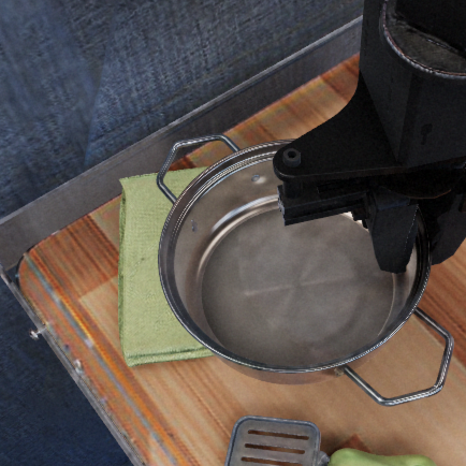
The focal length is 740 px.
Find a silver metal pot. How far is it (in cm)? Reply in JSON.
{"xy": [215, 252], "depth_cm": 31.0}
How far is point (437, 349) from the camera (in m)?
0.343
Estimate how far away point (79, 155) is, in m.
0.444
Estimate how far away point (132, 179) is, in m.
0.383
